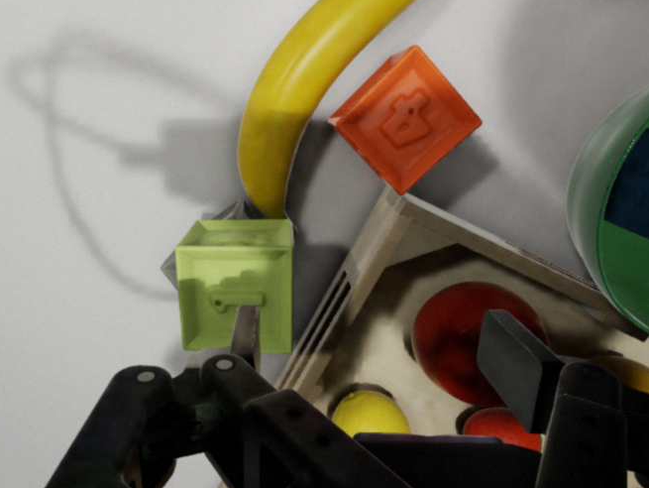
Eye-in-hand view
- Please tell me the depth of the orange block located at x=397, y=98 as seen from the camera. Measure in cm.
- 25.0 centimetres
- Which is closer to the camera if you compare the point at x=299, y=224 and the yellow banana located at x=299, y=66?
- the yellow banana located at x=299, y=66
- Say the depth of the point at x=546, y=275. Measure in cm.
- 28.1 centimetres
